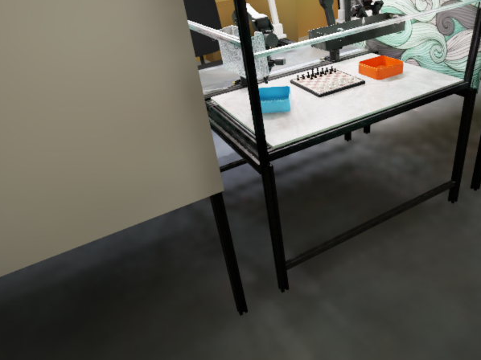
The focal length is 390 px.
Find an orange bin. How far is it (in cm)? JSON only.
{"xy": [380, 63], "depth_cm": 226.3}
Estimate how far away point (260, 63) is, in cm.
137.9
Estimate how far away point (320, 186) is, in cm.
264.1
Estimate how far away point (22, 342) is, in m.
1.786
